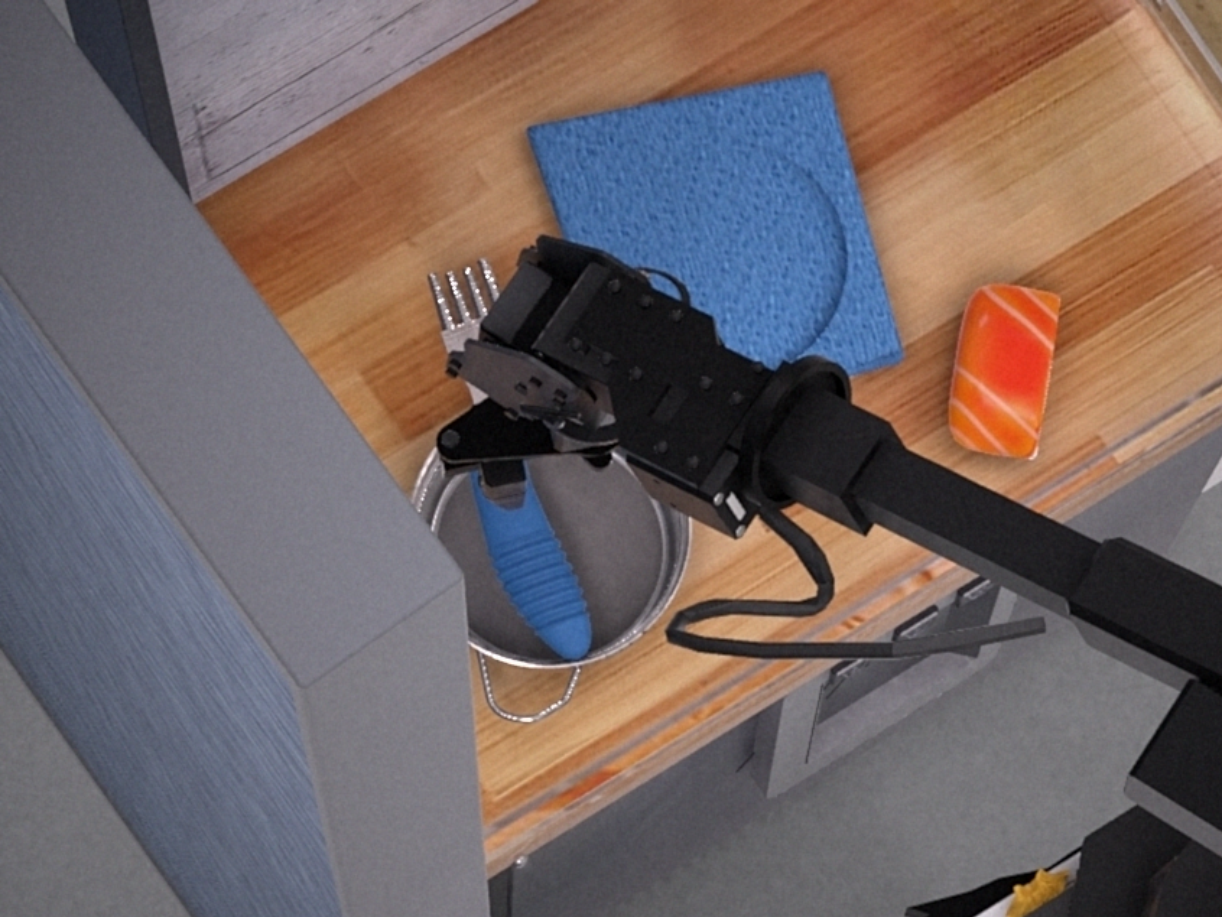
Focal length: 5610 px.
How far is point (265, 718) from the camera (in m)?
1.496
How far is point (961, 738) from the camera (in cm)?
254.7
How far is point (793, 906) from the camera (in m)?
2.525
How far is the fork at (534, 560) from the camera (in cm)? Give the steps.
Real size: about 2.4 cm
Endpoints: (495, 578), (558, 550)
Size in pixels = sqrt((558 - 495)^2 + (578 - 550)^2) = 69 px
Distance = focal length * real size / size in pixels = 5610 * 2.4 / 69 = 195.1 cm
